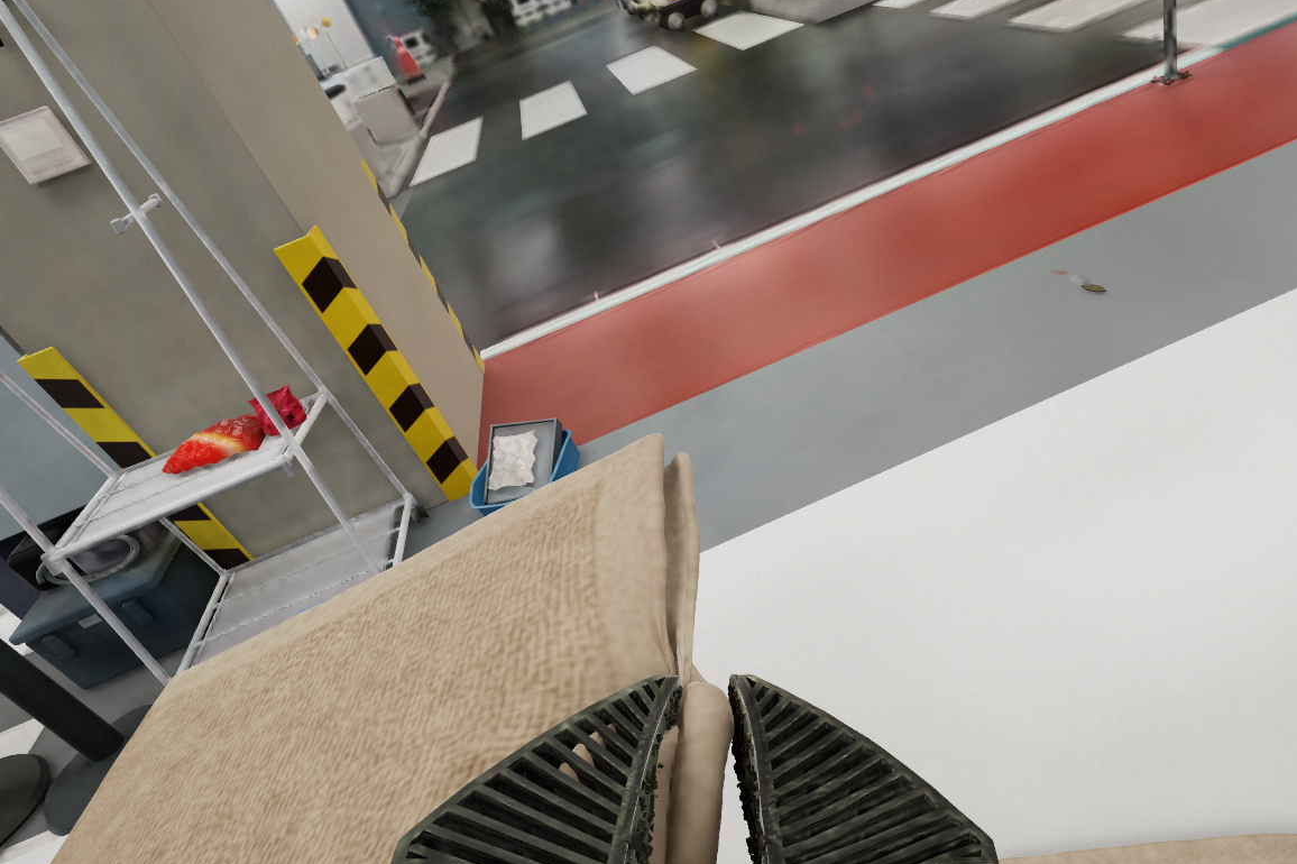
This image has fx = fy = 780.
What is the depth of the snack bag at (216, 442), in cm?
168.2
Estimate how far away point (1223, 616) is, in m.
0.38
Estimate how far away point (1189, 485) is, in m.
0.44
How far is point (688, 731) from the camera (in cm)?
12.0
